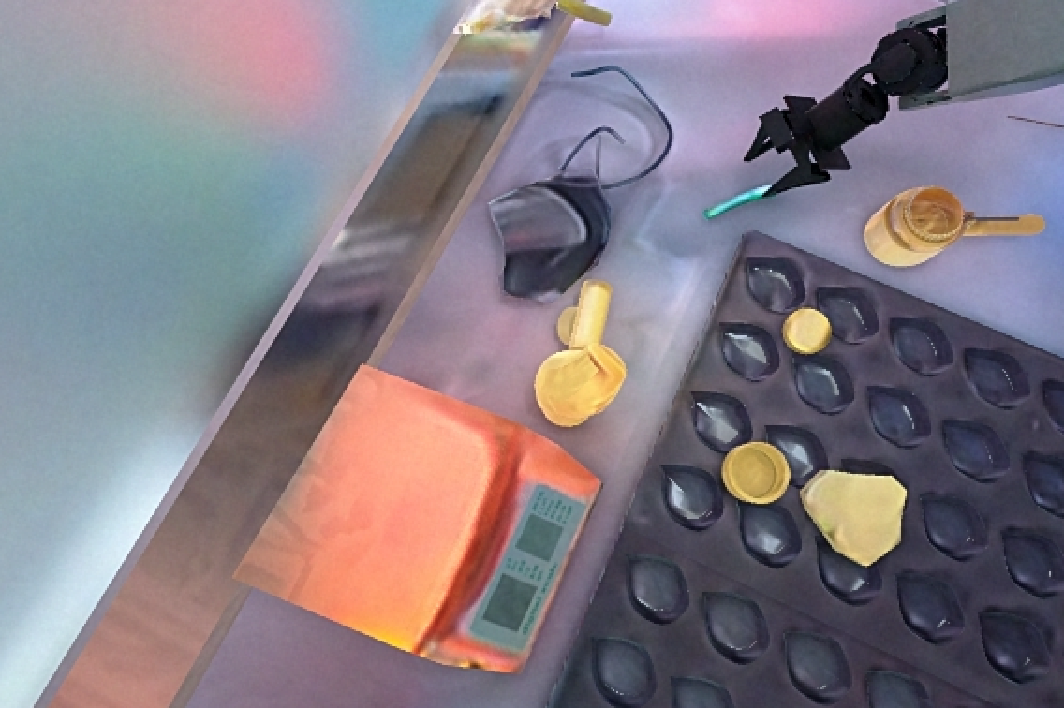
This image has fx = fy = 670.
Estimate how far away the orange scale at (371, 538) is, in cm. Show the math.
Physical size ≈ 32.4 cm
Edge pixels: (298, 467), (561, 580)
Size in the image = √((561 − 298)² + (580 − 467)²) = 286 px
Depth = focal length × physical size ÷ size in the image = 670 × 32.4 ÷ 286 = 75.9 cm
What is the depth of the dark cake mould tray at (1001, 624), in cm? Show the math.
Physical size ≈ 41.7 cm
Edge pixels: (877, 647), (1008, 335)
Size in the image = √((1008 − 877)² + (647 − 335)²) = 338 px
Depth = focal length × physical size ÷ size in the image = 670 × 41.7 ÷ 338 = 82.7 cm
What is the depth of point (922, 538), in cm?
78.8
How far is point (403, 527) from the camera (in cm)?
72.1
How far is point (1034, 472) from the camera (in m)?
0.83
